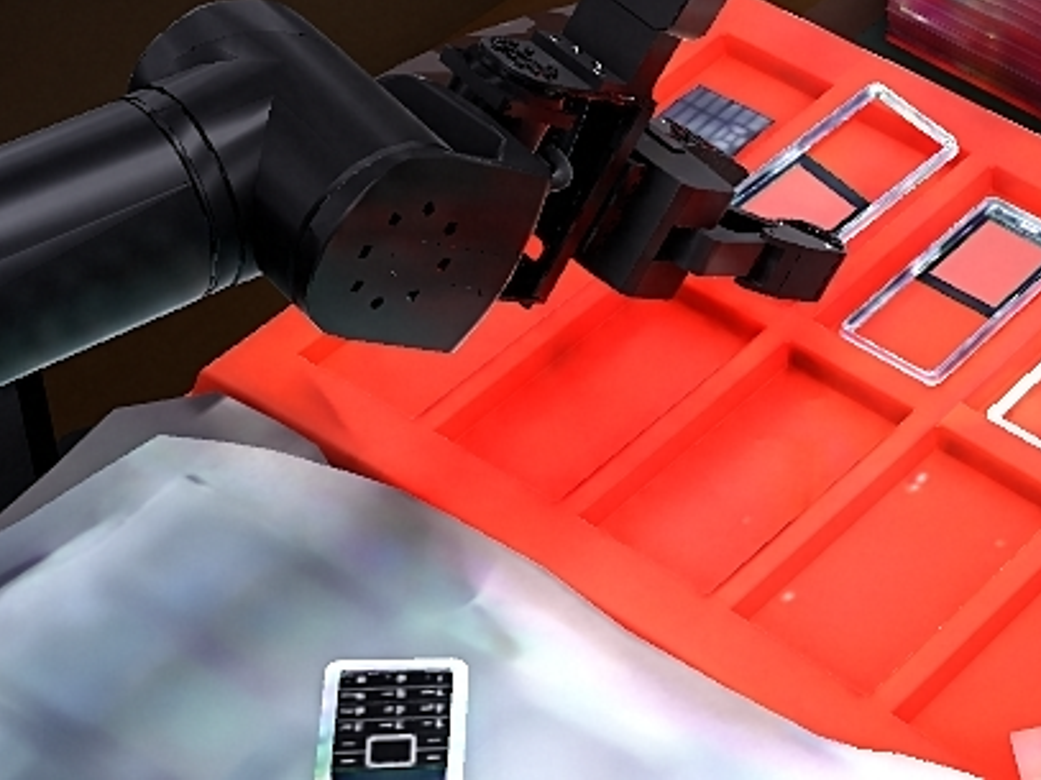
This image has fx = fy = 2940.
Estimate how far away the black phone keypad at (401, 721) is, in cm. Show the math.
Physical size ≈ 4.5 cm
Opposite edges: (335, 721), (450, 721)
Apparent size = 450 - 335 = 115 px
Distance = focal length × physical size / apparent size = 2940 × 4.5 / 115 = 115.0 cm
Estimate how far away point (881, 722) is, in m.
1.177
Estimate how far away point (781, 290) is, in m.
1.262
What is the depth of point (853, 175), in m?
1.459
